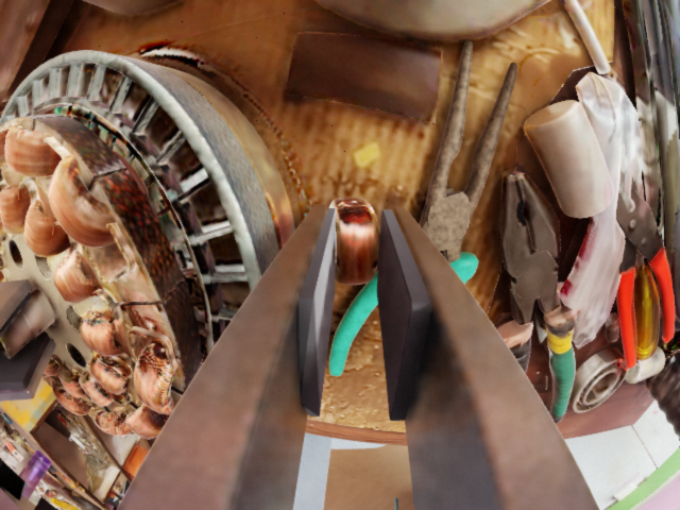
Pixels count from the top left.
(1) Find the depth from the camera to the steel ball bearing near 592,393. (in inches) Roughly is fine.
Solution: Around 6 inches.
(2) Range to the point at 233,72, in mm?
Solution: Its depth is about 101 millimetres.
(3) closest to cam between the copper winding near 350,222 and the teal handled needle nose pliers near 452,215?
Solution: the copper winding
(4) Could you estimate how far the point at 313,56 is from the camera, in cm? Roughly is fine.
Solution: 10 centimetres or so.
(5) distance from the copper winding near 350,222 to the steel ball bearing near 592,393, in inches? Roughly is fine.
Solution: Best guess: 10 inches.
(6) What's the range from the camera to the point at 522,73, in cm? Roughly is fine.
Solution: Estimated at 9 centimetres.
